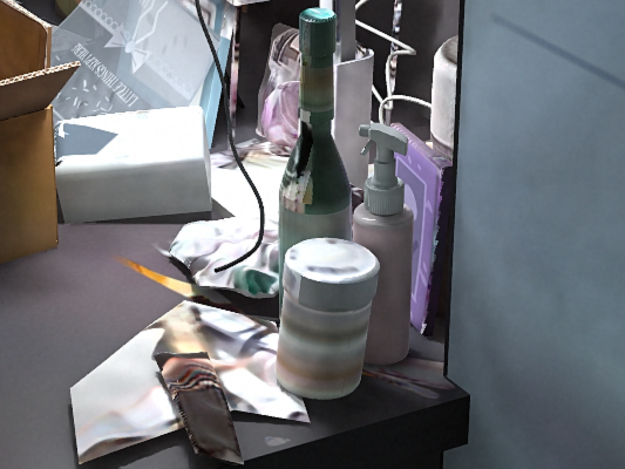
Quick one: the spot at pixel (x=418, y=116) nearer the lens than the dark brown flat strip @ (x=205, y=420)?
No

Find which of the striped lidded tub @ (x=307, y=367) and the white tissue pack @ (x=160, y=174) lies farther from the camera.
Out of the striped lidded tub @ (x=307, y=367) and the white tissue pack @ (x=160, y=174), the one further from the camera is the white tissue pack.

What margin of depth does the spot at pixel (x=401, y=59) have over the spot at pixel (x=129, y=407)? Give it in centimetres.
Relative to the camera, the spot at pixel (x=401, y=59) is deeper than the spot at pixel (x=129, y=407) by 48 cm.

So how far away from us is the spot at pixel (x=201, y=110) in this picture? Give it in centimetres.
The estimated depth of the spot at pixel (x=201, y=110) from the camera is 179 cm.

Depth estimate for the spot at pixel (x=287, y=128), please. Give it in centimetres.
The range from the camera to the spot at pixel (x=287, y=128) is 181 cm.

